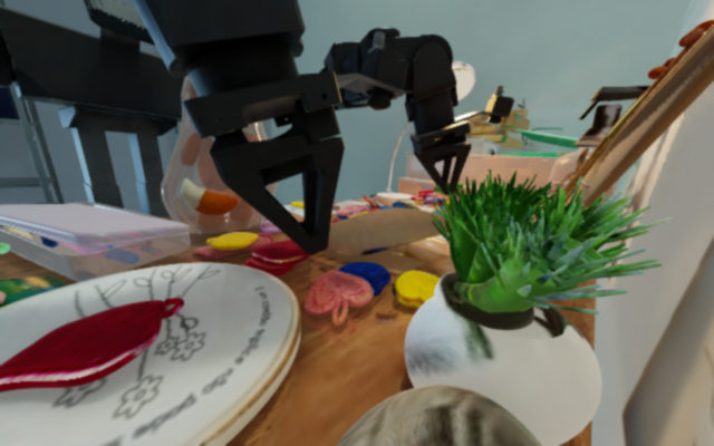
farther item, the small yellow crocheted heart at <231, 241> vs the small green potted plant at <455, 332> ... The small yellow crocheted heart.
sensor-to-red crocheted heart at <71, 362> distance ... 8.3 cm.
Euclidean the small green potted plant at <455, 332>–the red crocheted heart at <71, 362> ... 14.2 cm.
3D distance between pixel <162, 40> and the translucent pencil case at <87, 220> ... 18.7 cm.
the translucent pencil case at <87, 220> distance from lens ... 18.9 cm.
